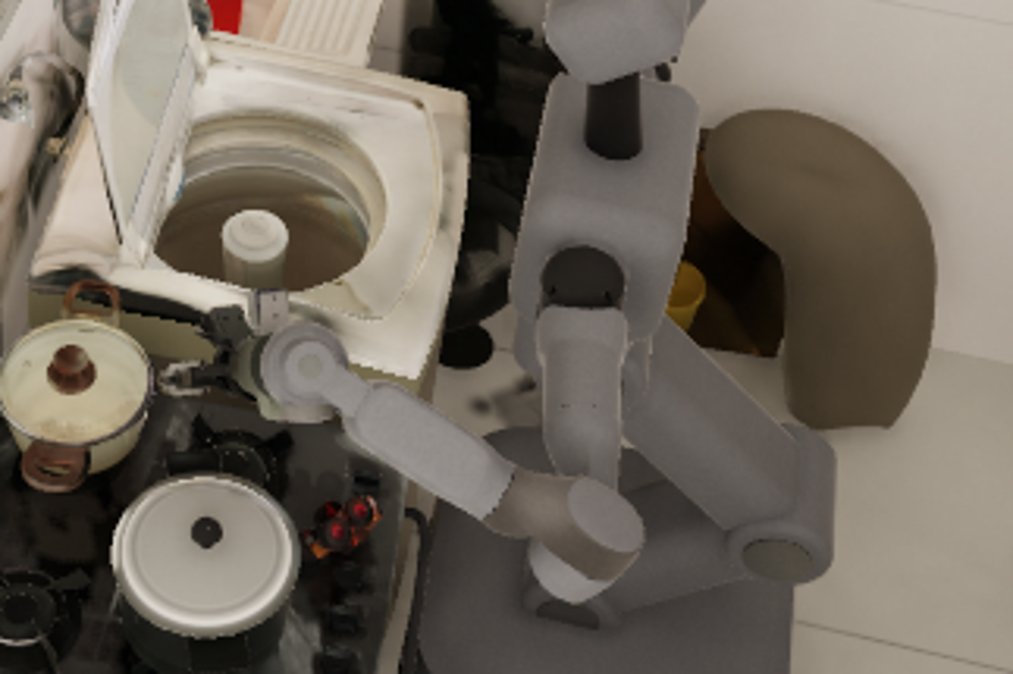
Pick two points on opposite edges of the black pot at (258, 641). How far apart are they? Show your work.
Actual span ≈ 17.7 cm
Edges: (129, 637), (279, 640)
Span in the image = sqrt((279 - 129)^2 + (640 - 637)^2) = 150 px
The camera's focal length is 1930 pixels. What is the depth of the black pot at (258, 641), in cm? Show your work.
Distance = focal length * actual span / span in the image = 1930 * 17.7 / 150 = 227.7 cm
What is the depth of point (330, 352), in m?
2.029
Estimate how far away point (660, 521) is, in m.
2.903
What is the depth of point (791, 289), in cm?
344.8
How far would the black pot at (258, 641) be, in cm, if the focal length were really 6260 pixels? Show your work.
Distance = focal length * actual span / span in the image = 6260 * 17.7 / 150 = 738.7 cm
